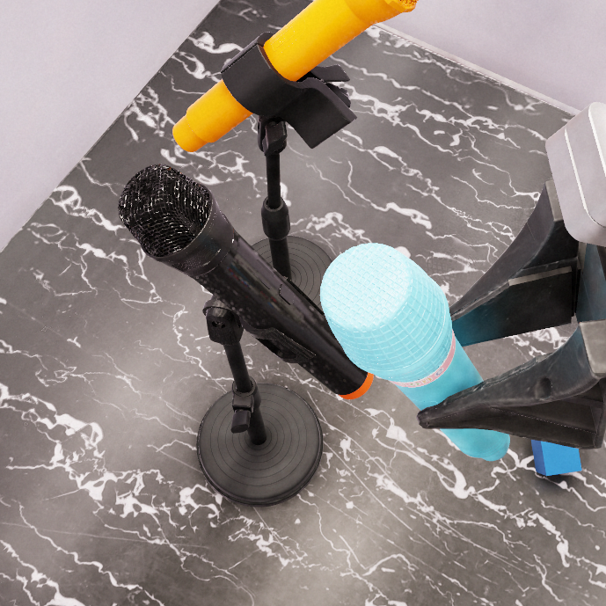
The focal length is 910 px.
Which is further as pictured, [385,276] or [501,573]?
[501,573]

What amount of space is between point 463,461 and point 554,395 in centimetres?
49.6

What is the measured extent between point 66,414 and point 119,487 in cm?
9.1

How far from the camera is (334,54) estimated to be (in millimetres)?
1051

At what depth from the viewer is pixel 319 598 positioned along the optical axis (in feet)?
2.563

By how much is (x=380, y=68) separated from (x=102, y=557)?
61.0 centimetres

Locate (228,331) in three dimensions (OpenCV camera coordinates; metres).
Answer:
(-0.049, 0.018, 0.595)

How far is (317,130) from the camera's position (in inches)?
25.98

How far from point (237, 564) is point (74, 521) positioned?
0.504 ft

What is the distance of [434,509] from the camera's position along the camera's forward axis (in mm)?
813

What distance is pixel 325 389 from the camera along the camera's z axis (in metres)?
0.867

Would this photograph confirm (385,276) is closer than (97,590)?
Yes

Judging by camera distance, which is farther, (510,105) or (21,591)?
(510,105)

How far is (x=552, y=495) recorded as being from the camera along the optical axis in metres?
0.816

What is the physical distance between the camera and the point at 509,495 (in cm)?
81.7

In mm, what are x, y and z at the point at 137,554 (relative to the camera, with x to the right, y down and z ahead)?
(-146, 222, 802)

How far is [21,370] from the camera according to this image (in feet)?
2.896

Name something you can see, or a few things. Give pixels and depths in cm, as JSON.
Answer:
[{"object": "light blue microphone", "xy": [400, 340], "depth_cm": 33.5}, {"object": "black round base stand", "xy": [331, 114], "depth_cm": 64.9}, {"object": "black microphone", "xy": [195, 224], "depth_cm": 48.3}]
